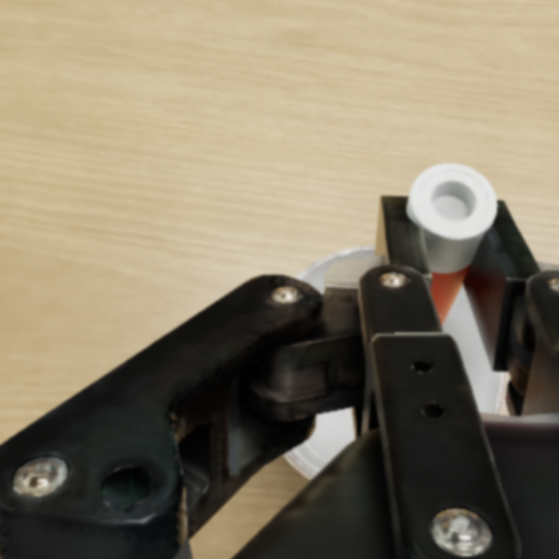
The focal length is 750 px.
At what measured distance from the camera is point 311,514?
85 millimetres

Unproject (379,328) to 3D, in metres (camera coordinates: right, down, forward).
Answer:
(0.015, 0.007, 0.112)

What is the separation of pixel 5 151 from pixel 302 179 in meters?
0.162

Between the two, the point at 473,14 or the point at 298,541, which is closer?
the point at 298,541

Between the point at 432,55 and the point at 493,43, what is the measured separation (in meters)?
0.039

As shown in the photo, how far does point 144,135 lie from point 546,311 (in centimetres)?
34.1

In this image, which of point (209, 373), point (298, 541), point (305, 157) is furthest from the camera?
point (305, 157)

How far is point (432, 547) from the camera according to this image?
0.236ft

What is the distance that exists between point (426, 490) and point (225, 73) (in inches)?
15.21

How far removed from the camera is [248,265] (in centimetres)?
40.4

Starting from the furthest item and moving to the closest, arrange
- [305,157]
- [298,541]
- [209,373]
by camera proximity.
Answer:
1. [305,157]
2. [209,373]
3. [298,541]

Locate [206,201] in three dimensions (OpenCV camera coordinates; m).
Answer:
(-0.039, -0.043, 0.414)

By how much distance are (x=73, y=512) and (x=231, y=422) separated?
0.044m

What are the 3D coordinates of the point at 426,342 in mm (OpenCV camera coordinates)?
(20, 9, 102)

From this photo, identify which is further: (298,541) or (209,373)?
(209,373)

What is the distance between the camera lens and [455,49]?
1.434 ft

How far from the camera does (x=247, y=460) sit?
121 millimetres

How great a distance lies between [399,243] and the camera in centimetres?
14.3

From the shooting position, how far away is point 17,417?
385 millimetres

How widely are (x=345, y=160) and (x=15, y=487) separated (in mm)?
351

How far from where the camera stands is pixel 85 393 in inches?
3.91

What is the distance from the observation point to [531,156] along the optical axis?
1.371ft
